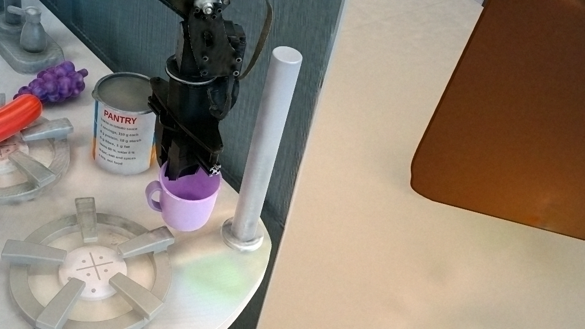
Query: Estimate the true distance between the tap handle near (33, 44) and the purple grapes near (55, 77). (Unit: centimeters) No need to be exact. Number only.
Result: 7
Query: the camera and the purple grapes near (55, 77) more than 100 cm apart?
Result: no
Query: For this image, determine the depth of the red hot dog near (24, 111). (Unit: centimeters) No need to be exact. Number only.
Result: 62
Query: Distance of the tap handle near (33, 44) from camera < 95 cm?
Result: yes
